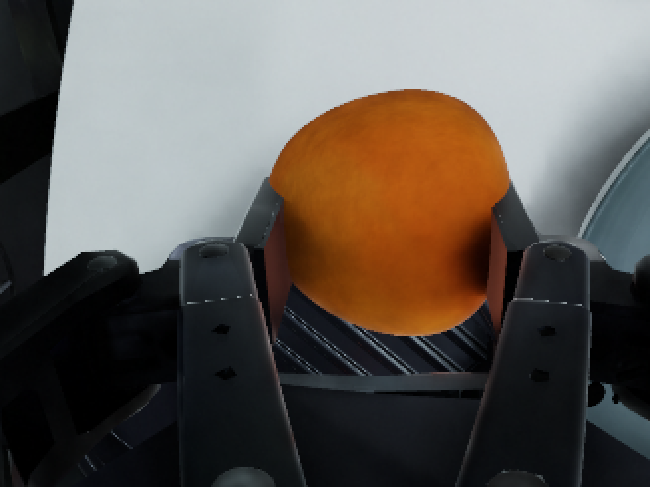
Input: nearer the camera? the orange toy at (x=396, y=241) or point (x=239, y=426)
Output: point (x=239, y=426)
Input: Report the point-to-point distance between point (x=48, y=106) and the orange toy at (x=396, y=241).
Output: about 943 mm
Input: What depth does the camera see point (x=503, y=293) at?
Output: about 117 mm
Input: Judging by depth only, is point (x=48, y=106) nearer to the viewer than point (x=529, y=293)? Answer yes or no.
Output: no
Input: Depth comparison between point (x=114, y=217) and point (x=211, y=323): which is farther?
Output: point (x=114, y=217)
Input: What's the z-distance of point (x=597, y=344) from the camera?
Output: about 102 mm
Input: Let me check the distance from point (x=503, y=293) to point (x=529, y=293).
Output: about 23 mm
